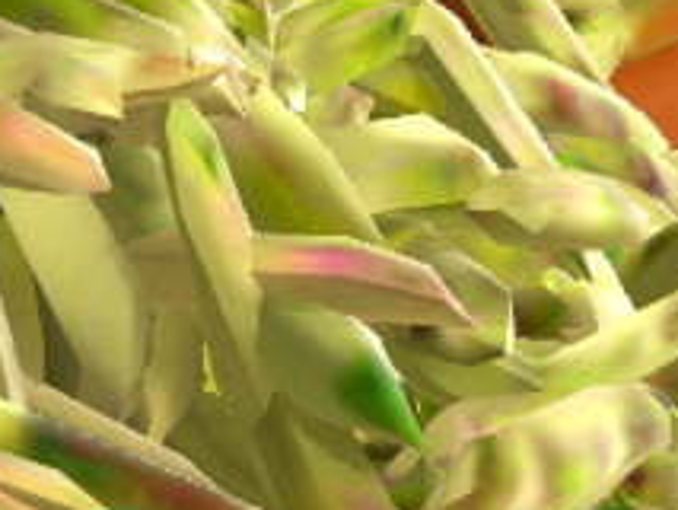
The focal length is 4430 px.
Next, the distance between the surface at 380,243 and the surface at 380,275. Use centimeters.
1.7 cm
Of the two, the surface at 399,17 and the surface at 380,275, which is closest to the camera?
The surface at 380,275
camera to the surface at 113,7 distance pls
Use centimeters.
38.9 cm
